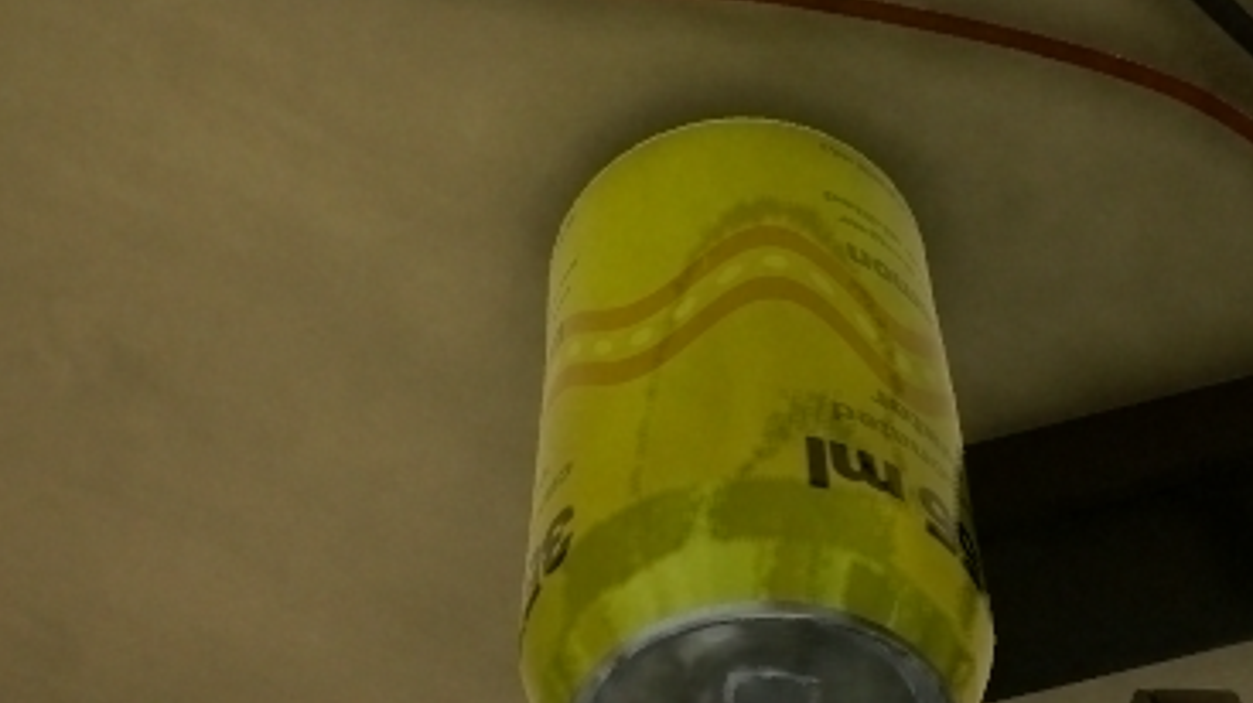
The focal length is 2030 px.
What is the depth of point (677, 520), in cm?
26.2
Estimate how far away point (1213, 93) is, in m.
0.343
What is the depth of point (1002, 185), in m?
0.356
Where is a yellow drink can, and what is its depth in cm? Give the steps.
Pixel: (698, 302)
Endpoints: (532, 505), (973, 505)
Size in the image = 973 - 532 = 441 px
Physical size ≈ 6.2 cm
Depth = focal length × physical size / size in the image = 2030 × 6.2 / 441 = 28.5 cm
